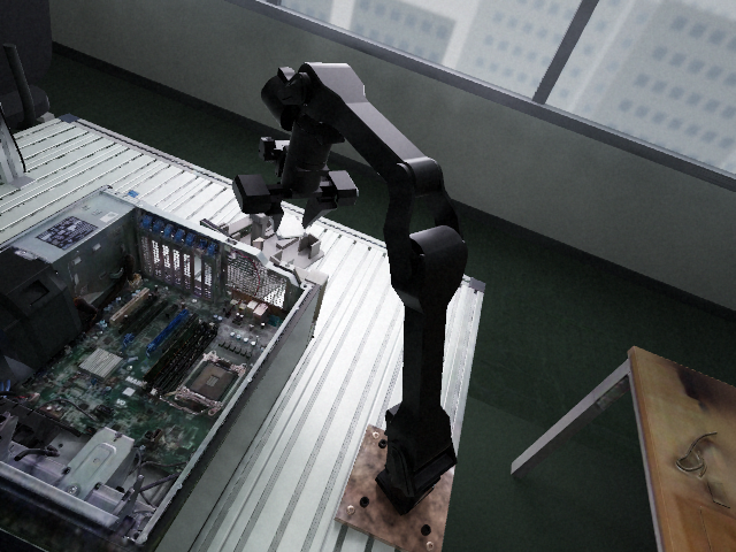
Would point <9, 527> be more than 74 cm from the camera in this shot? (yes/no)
No
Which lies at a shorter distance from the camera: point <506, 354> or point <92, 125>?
Point <92, 125>
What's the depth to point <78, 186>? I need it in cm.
96.6 cm
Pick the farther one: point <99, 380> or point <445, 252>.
Point <99, 380>
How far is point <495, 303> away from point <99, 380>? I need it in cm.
202.6 cm
